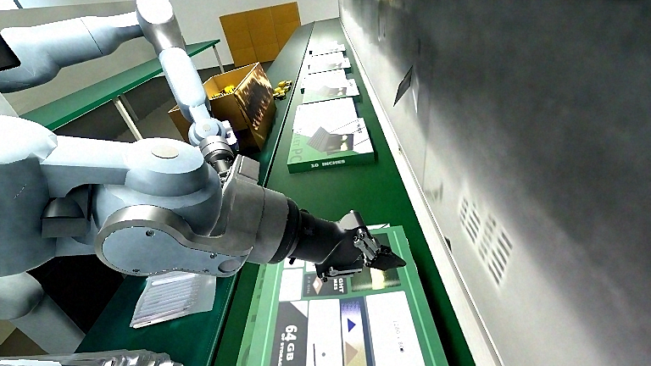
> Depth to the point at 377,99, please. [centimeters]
124.4 cm.
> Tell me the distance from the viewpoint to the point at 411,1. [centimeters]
58.1 cm.
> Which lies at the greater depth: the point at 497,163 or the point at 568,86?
The point at 497,163.
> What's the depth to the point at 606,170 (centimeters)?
18.9 cm.
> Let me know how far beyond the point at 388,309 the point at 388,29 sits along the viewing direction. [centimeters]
44.0 cm.
